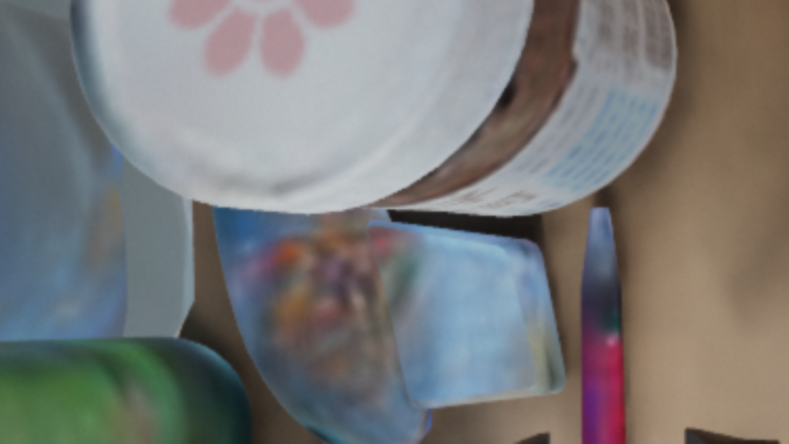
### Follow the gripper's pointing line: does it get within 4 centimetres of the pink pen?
Yes

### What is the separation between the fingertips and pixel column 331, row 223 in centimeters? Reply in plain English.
9.4 centimetres in a straight line.

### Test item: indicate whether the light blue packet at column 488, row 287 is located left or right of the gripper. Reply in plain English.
The answer is left.

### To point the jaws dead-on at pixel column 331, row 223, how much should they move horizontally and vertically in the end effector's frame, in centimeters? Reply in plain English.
You'd move 6.6 centimetres left and 3.7 centimetres up.

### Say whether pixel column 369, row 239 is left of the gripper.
Yes

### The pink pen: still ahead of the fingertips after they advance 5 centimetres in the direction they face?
No

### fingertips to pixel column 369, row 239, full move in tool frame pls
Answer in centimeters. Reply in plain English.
Go 5.7 centimetres left, 3.3 centimetres up and 5.8 centimetres forward.

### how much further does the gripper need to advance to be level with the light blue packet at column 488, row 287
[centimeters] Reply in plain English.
Roughly 4.1 centimetres ahead of the tips.

